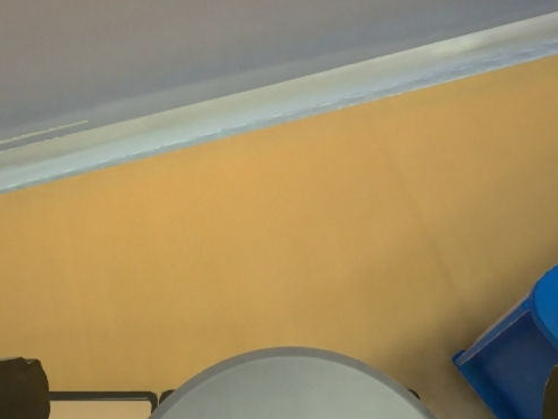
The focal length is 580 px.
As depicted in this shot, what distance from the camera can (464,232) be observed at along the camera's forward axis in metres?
0.267

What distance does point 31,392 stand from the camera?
0.304 ft

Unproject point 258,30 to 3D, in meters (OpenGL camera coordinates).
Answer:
(-0.010, 0.092, -0.296)

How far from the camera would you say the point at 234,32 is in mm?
292

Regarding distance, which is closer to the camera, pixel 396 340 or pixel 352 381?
pixel 352 381

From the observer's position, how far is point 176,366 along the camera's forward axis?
0.240 meters

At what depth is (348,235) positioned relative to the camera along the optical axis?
267 millimetres

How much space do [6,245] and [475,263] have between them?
21.5cm

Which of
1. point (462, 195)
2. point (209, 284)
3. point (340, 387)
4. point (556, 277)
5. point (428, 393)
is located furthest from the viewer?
point (462, 195)

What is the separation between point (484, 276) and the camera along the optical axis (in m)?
0.257

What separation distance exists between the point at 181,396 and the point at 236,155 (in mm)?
208

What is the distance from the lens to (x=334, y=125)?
296 millimetres

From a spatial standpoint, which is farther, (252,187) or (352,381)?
(252,187)

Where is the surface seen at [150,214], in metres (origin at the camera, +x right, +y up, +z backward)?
(-0.061, -0.002, -0.273)

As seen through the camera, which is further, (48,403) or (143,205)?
(143,205)

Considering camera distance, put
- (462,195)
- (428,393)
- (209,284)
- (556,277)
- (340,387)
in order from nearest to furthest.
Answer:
1. (340,387)
2. (556,277)
3. (428,393)
4. (209,284)
5. (462,195)

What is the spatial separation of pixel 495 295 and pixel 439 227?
0.039 m

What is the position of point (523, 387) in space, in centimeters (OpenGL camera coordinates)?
(8.7, -6.3, -20.4)

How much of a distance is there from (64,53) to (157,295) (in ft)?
0.401

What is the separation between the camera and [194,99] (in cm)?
32.7

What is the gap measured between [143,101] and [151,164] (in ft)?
0.159

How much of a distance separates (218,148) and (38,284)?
106 millimetres

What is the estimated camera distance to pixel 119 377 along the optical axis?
0.238 meters
